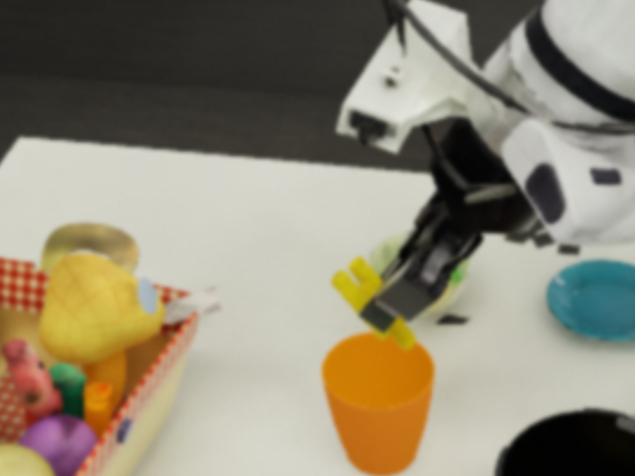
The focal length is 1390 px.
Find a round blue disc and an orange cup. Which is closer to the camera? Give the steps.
Round blue disc: at (594, 299), depth ≈ 111.4 cm
Orange cup: at (374, 404), depth ≈ 100.9 cm
Comparison: 100.9 < 111.4
Closer to the camera: orange cup
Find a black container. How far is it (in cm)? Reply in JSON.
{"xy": [591, 467], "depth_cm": 92.2}
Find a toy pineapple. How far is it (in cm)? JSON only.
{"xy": [117, 313], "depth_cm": 93.7}
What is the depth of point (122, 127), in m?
2.834
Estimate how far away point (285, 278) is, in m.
1.170
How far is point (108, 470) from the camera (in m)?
0.923
